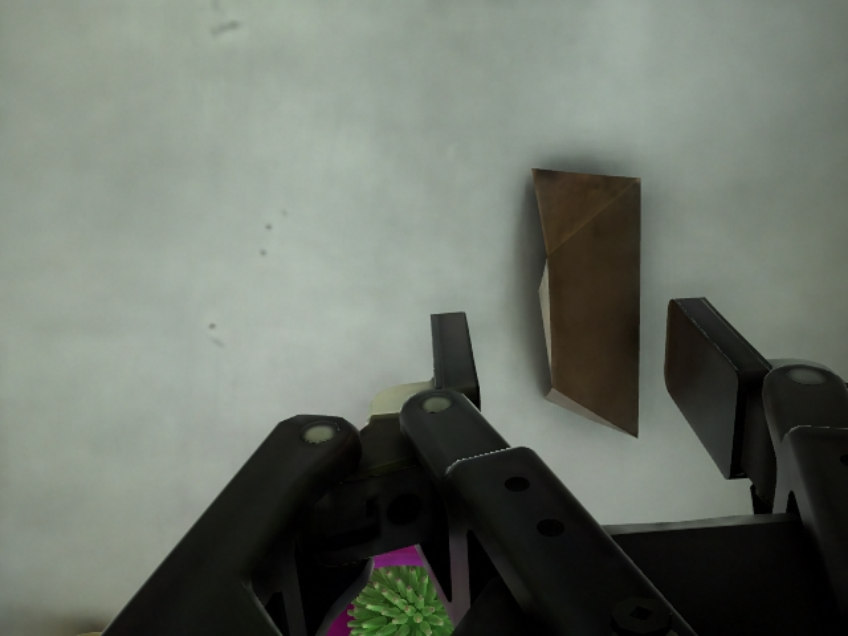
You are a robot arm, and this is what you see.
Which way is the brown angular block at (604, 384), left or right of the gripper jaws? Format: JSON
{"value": "right"}
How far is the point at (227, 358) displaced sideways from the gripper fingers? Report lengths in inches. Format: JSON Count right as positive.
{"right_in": -3.2}
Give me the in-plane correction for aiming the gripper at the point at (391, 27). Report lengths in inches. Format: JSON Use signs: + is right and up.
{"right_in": -1.4, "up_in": 2.5}
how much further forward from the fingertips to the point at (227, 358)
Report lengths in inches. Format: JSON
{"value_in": 1.3}
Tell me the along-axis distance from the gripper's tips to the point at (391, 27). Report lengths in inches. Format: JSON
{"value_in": 1.3}
